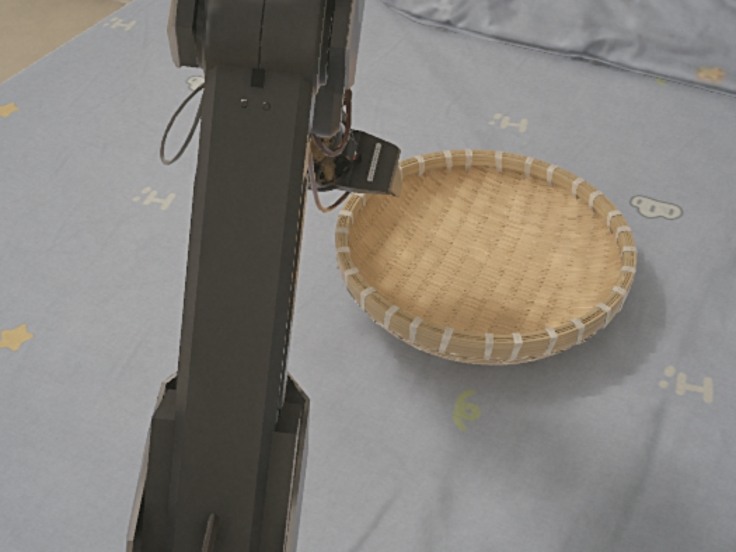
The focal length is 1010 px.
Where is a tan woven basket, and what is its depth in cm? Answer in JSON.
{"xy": [505, 251], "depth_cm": 104.0}
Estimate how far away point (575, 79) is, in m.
1.30
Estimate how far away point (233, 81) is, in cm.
46.1
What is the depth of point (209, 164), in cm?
46.9
